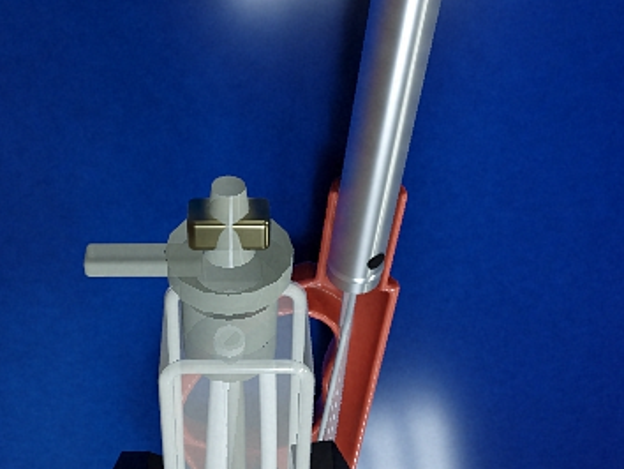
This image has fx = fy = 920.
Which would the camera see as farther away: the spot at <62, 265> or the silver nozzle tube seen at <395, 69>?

the spot at <62, 265>

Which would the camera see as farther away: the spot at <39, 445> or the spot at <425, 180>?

the spot at <39, 445>

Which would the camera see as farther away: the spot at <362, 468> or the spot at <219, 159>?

the spot at <362, 468>

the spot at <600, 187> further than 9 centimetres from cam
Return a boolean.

true

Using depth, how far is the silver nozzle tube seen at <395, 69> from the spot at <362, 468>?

around 11.2 centimetres

